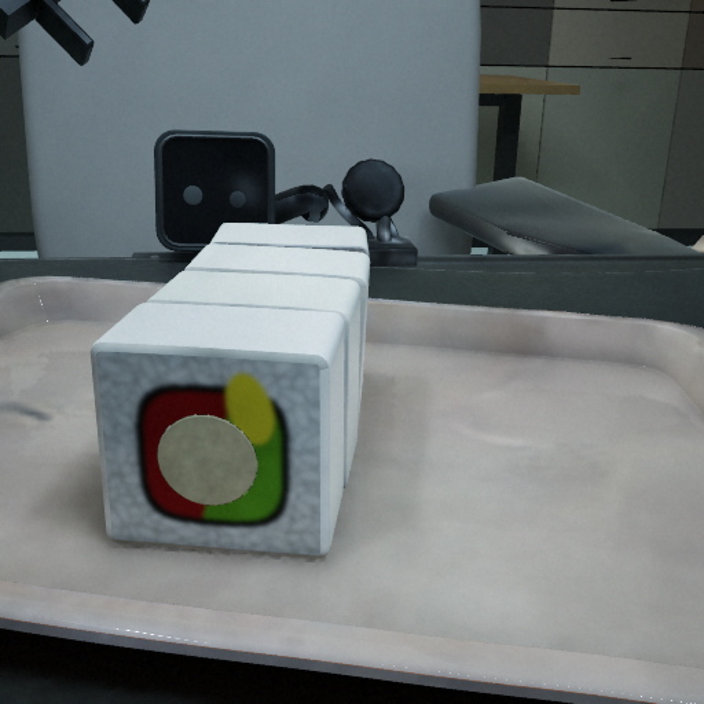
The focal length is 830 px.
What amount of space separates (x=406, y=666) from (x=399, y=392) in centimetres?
10.5

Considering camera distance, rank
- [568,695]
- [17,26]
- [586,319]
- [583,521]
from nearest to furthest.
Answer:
[568,695] < [583,521] < [586,319] < [17,26]

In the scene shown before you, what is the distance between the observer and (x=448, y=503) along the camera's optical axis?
0.503 ft

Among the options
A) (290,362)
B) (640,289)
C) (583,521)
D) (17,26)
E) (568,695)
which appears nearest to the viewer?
(568,695)

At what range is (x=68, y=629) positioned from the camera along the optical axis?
107mm

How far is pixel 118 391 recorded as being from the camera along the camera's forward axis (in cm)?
12.9

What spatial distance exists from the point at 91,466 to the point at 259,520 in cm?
4.7

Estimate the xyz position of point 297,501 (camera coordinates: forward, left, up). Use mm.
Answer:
(133, 9, -24)

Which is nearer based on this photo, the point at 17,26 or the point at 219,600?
the point at 219,600

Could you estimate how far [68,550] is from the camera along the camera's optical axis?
13.8 centimetres

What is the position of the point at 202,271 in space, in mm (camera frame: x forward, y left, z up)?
(165, 30, 16)

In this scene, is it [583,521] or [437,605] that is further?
[583,521]

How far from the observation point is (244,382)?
0.126m

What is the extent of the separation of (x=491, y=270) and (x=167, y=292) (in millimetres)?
201

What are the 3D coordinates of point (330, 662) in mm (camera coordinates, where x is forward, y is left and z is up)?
(102, 3, -38)

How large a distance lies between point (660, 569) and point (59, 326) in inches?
7.07

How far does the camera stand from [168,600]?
12.7cm

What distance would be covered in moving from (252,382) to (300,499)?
0.83 inches

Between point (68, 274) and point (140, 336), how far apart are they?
19.5 centimetres

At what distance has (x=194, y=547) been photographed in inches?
5.44

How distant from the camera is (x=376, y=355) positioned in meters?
0.227

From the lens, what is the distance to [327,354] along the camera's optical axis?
0.126m

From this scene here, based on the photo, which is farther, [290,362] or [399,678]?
[290,362]
